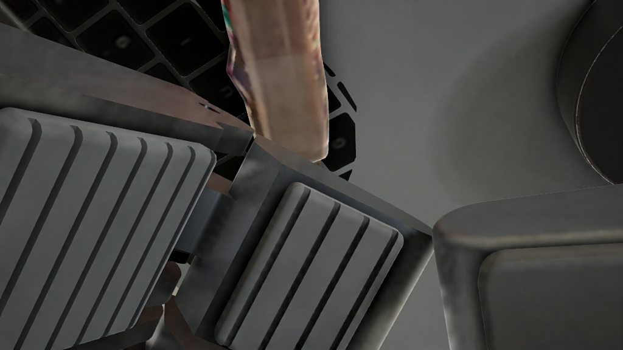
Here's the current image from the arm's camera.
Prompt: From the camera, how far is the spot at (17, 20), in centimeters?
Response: It's roughly 17.6 centimeters from the lens.

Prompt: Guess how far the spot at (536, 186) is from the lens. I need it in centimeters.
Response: 20.0 centimeters, roughly.

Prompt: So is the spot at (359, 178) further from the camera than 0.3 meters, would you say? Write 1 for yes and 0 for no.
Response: 0

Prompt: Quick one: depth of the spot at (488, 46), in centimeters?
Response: Looks like 17.3 centimeters.

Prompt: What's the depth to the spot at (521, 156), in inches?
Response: Roughly 7.6 inches from the viewpoint.

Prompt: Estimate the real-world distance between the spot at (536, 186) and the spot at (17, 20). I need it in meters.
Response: Around 0.164 meters, point to point.

